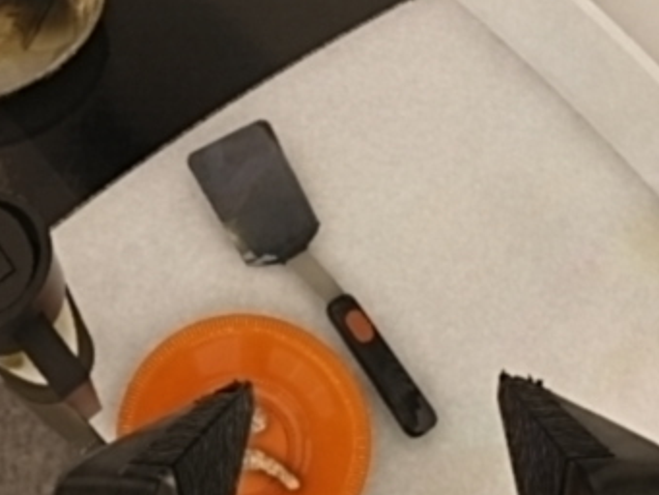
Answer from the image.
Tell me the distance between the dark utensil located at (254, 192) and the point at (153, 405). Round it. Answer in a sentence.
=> I get 18 centimeters.
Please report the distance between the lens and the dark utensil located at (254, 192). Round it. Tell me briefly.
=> Estimated at 53 centimeters.
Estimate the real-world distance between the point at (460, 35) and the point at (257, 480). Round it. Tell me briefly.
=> approx 47 centimeters
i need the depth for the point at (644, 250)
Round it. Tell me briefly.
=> Roughly 61 centimeters from the viewpoint.
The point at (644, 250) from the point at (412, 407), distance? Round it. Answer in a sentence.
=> They're about 30 centimeters apart.
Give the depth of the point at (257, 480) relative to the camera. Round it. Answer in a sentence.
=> It's 46 centimeters away.
